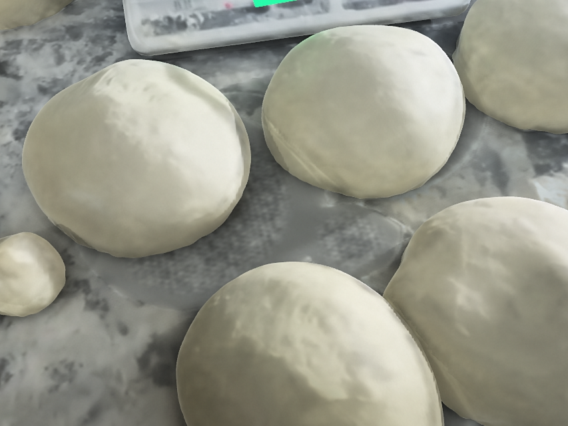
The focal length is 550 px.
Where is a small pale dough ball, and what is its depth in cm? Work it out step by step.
Pixel: (18, 290)
Endpoints: (6, 236), (32, 314)
Size in the image = sqrt((32 - 6)^2 + (314 - 236)^2) = 82 px
Real size ≈ 5.8 cm
Distance from the camera = focal length * real size / size in the image = 550 * 5.8 / 82 = 38.9 cm
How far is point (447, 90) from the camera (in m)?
0.436
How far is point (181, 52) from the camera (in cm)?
52.7
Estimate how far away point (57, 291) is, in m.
0.393
